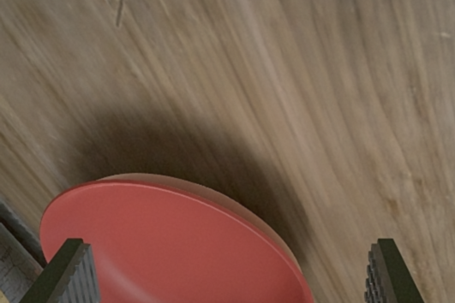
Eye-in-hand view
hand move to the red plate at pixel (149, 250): 68 mm to the left / 98 mm down / 135 mm forward
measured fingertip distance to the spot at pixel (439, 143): 129 mm
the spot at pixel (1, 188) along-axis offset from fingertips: 185 mm
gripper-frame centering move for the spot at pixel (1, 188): 184 mm to the left / 79 mm down
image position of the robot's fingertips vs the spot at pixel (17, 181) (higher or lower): lower
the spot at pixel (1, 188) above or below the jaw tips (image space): above
